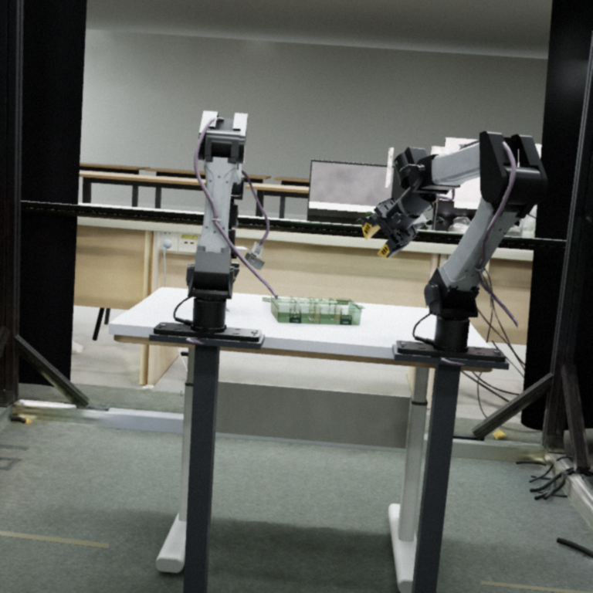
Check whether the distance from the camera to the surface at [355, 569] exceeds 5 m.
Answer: Nope
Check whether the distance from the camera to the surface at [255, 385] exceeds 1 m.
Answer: Yep
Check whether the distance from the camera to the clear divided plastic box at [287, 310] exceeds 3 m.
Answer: Nope
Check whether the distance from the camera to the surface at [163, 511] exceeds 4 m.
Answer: Nope
